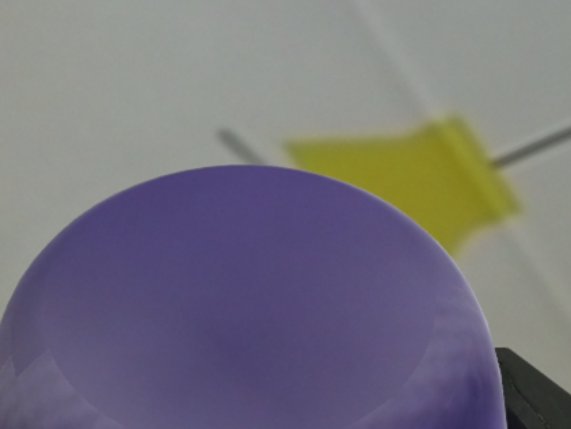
Operator: Check whether the distance from the camera to the spot at <252, 243> exceeds 9 cm. Format: JSON
Robot: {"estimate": false}
Operator: What's the depth of the spot at <10, 398> in this frame? Measure in cm. Format: JSON
Robot: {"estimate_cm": 6.2}
Operator: What is the depth value of the spot at <460, 368>? Measure in cm. Format: JSON
Robot: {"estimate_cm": 6.3}
Operator: Need depth of the spot at <490, 418> from the camera. Measure in cm. Format: JSON
Robot: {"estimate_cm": 6.5}
Operator: From where this photo was taken, how far away is the spot at <34, 378>? Measure in cm. Format: JSON
Robot: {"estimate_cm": 6.1}
Operator: Is the camera more than 4 cm away from the spot at <134, 194>? Format: JSON
Robot: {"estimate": true}
Operator: At what distance from the camera does the spot at <415, 231> appear? Measure in cm. Format: JSON
Robot: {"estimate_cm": 7.3}
